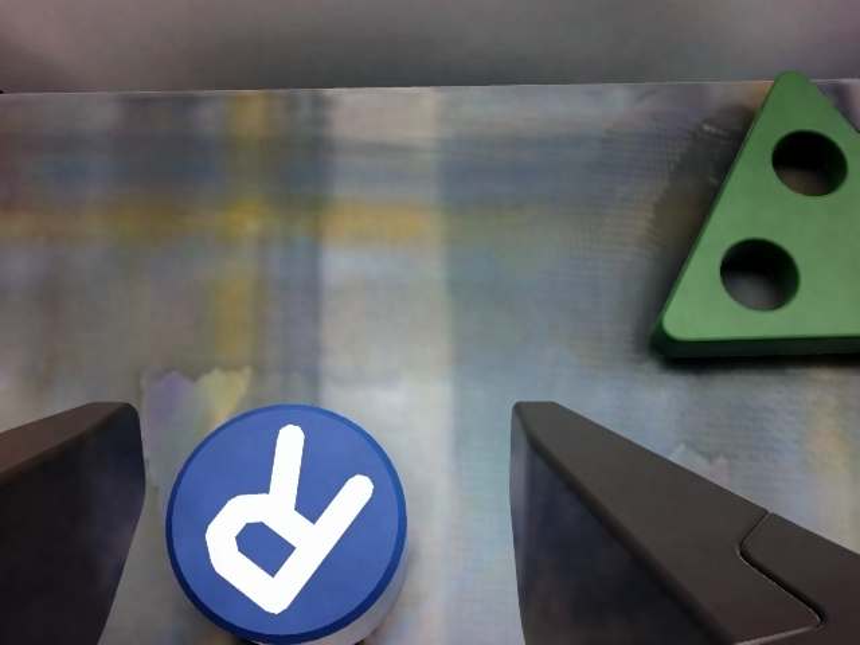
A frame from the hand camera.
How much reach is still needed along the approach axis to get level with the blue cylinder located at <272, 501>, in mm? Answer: 14 mm or so.
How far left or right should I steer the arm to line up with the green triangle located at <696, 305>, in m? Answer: Maybe 0.050 m right.
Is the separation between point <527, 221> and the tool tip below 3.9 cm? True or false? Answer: False.
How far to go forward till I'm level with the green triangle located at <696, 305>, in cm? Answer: Roughly 5.2 cm ahead of the tips.
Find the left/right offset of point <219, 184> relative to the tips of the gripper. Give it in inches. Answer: About 1.0 in left, I think.
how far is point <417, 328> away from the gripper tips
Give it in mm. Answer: Around 58 mm, I'd say.
